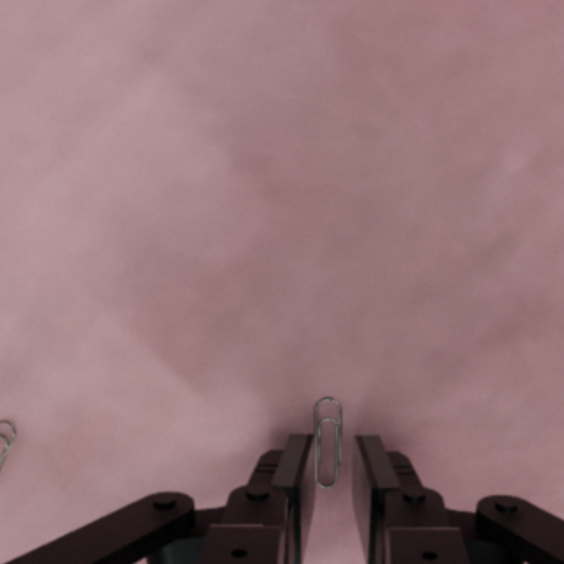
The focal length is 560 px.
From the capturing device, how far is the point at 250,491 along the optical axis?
0.349 feet

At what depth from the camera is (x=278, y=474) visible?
0.396 ft

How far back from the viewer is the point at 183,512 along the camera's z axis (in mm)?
101

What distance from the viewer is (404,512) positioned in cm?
9.8

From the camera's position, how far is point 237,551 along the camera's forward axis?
0.078 metres

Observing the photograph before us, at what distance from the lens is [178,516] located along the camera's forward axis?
0.324 feet

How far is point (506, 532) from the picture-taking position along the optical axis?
0.293 ft

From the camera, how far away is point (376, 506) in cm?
11.2
